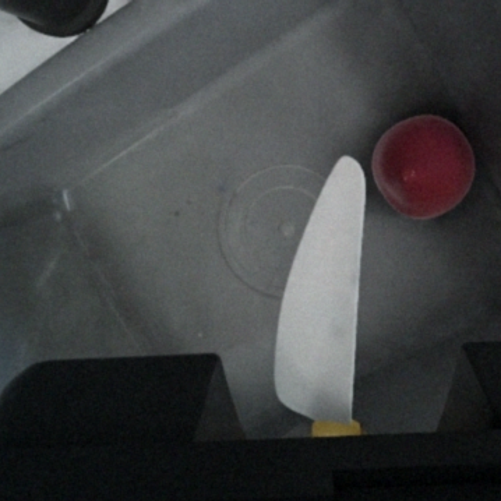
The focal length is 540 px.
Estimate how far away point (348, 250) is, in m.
0.15
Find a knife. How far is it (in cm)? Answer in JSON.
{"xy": [320, 318], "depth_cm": 15.5}
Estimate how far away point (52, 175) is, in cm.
23.6
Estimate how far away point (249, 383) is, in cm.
26.4
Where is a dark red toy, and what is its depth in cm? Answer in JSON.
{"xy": [423, 179], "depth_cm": 19.1}
